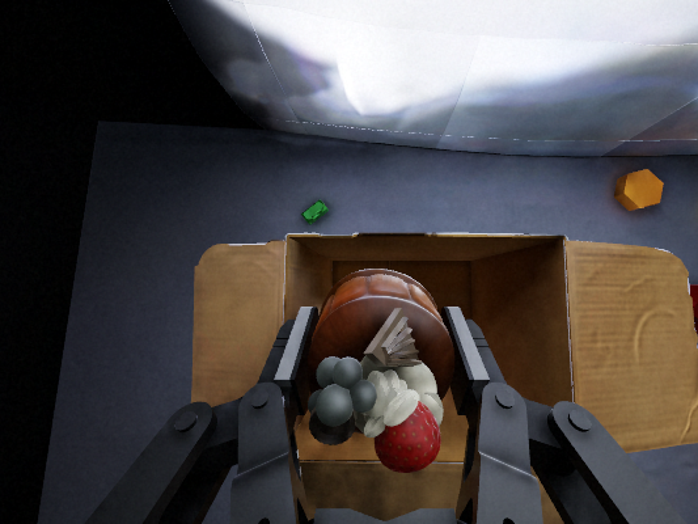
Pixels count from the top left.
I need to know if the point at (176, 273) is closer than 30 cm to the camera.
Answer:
No
